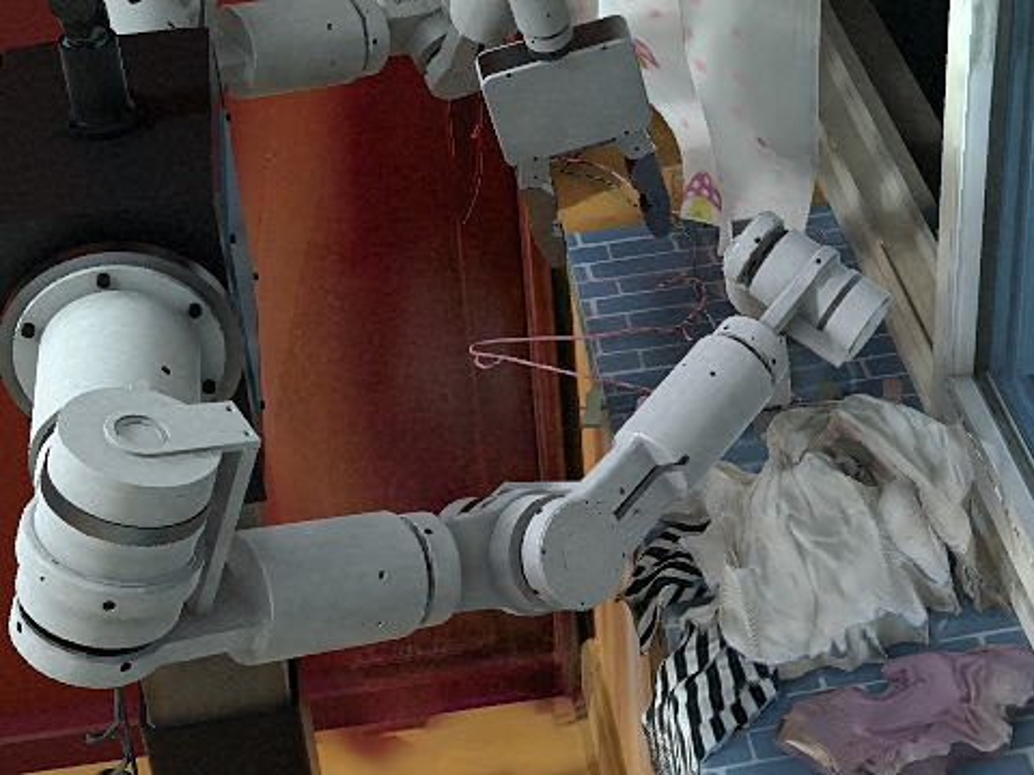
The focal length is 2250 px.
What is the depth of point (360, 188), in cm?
267.7
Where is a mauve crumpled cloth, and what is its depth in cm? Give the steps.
Position in the image: (897, 728)
Edge pixels: (777, 728), (1033, 702)
Apparent size = √((1033 - 777)² + (728 - 702)²) = 257 px
Physical size ≈ 22.4 cm
Depth = focal length · physical size / apparent size = 2250 · 22.4 / 257 = 196.1 cm
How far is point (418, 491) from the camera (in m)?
2.951
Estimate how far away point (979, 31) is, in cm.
198.9
